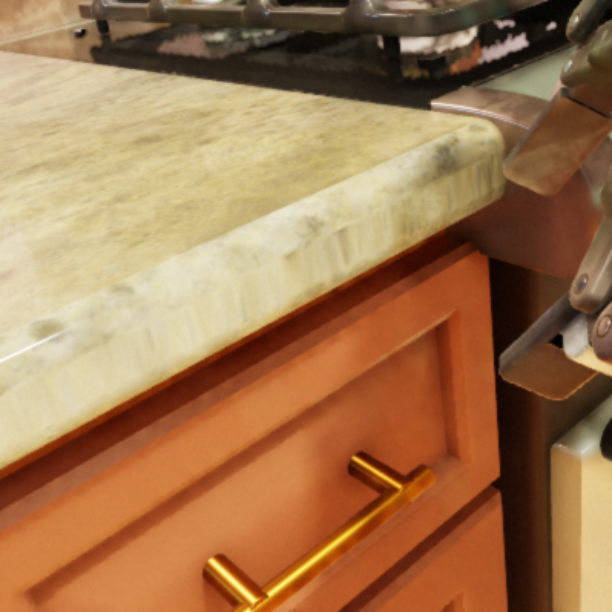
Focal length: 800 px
1. Do you think pixel (212, 238) or pixel (256, 95) is closer to the camera? Format: JSON
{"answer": "pixel (212, 238)"}
2. How far is pixel (467, 148) from where the picture was taken, in centimetres? Format: JSON
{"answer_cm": 33}
3. Please estimate how far pixel (243, 367) lies from pixel (212, 238). I need it in centimetres. Format: JSON
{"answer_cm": 6}
4. what is distance of pixel (396, 249) to the camera
I need it in centimetres. Format: JSON
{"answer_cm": 31}
5. How far does pixel (102, 299) lie from the point of view of this shot, in centimetres? Format: JSON
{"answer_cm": 24}
6. Pixel (467, 148) is how far from pixel (396, 249), in centimetres? Format: JSON
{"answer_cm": 5}
7. How far is pixel (243, 367) from me, looking through this camera, in centimetres? Format: JSON
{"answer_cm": 31}
